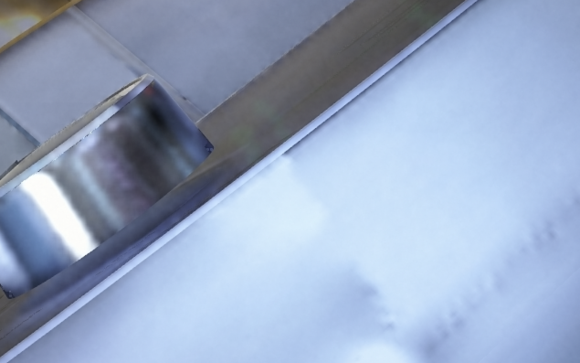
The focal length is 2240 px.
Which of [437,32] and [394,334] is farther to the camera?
[437,32]

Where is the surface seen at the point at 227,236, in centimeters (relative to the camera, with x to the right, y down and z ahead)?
(-1.1, 1.0, 40.1)

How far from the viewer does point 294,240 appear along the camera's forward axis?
40.2 cm

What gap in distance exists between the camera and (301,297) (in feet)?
1.301

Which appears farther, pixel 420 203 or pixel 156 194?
pixel 156 194

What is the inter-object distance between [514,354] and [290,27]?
252 millimetres

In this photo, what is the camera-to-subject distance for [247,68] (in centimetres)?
63.4

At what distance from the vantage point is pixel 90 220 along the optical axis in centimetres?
44.2

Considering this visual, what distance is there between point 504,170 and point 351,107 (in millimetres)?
31

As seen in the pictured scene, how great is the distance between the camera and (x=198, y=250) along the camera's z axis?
39.9 centimetres

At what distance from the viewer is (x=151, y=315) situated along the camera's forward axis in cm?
39.1

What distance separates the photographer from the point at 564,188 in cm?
41.6

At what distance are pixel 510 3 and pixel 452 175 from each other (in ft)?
0.141

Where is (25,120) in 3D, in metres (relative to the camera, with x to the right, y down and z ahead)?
(-0.072, -0.017, 0.612)

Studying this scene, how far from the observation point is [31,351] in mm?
386

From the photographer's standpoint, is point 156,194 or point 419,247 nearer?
point 419,247

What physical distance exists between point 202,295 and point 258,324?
1.1 centimetres
